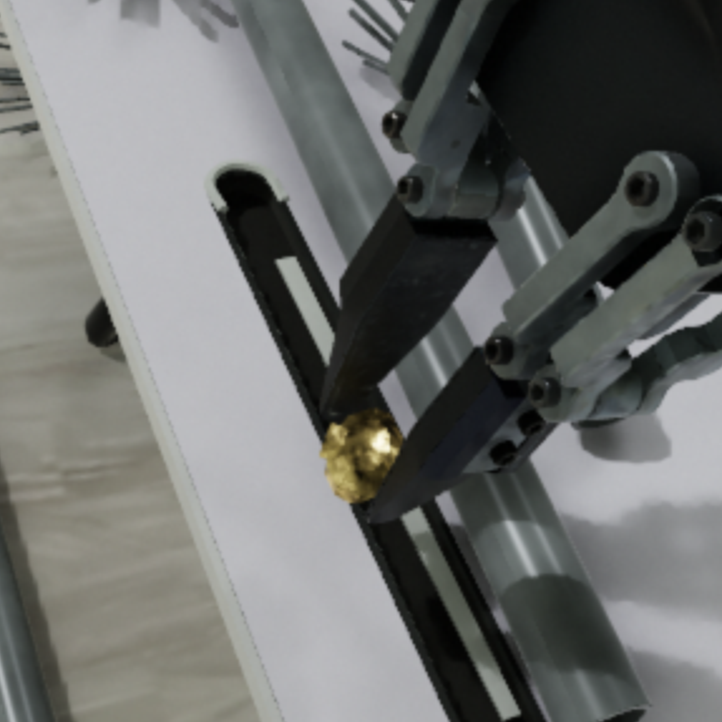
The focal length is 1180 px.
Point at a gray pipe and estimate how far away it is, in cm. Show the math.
Location: (527, 557)
Opposite edges: (508, 621), (591, 583)
Size in pixels = √((591 − 508)² + (621 − 583)²) = 91 px
Physical size ≈ 2.1 cm
Depth = focal length × physical size / size in pixels = 1180 × 2.1 / 91 = 27.2 cm
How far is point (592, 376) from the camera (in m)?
0.185
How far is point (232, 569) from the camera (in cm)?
28.0
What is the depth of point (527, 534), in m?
0.274
